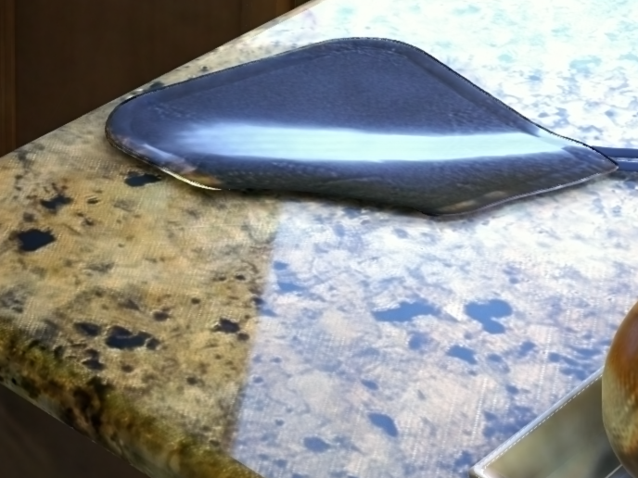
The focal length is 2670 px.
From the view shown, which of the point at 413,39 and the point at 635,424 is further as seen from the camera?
the point at 413,39

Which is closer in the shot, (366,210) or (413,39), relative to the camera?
(366,210)

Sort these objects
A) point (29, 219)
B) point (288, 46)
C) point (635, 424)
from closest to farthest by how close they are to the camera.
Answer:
point (635, 424) < point (29, 219) < point (288, 46)

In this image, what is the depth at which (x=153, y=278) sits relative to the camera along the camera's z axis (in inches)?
50.92

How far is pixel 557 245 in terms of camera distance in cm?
133.8

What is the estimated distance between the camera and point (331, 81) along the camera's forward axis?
1.45 m

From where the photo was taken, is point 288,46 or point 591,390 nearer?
point 591,390

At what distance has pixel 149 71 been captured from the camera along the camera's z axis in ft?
8.46

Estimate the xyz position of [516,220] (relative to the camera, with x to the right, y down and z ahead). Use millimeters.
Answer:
(100, -10, 1355)

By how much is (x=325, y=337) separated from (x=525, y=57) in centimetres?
30.0

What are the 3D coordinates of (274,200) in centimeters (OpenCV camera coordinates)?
(-2.2, -2.0, 135.8)

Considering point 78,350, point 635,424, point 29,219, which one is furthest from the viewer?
point 29,219

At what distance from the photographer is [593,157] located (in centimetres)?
139.8

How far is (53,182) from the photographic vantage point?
4.464ft

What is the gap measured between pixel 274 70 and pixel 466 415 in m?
0.31

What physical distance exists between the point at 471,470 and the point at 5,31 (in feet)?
5.39

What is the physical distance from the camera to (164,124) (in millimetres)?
1405

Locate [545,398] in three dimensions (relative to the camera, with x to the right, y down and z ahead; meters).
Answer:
(0.104, 0.074, 1.229)

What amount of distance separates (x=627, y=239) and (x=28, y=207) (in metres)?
0.30

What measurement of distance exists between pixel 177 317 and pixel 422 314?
0.385ft

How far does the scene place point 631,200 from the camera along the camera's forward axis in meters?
1.38

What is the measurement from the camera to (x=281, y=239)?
132.8 cm

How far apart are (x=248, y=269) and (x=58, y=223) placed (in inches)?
3.96
